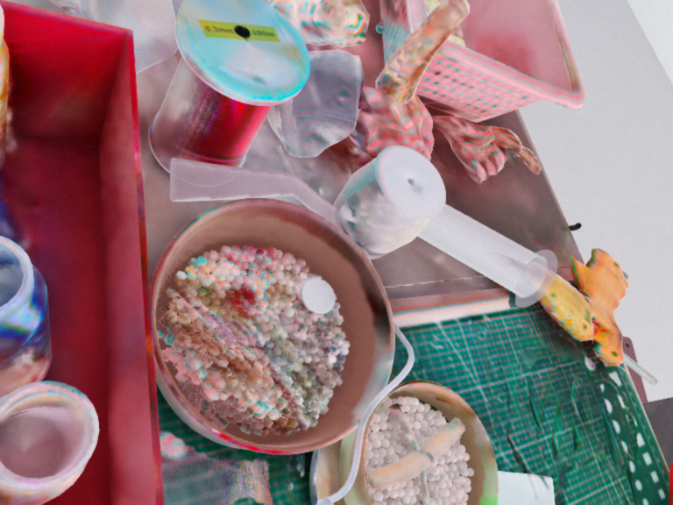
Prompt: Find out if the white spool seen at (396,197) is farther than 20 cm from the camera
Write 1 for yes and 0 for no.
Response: 1

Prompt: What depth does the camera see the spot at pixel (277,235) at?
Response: Roughly 36.4 cm

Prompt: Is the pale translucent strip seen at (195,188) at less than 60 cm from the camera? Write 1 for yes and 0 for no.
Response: 1

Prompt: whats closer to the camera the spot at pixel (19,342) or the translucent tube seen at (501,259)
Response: The spot at pixel (19,342)

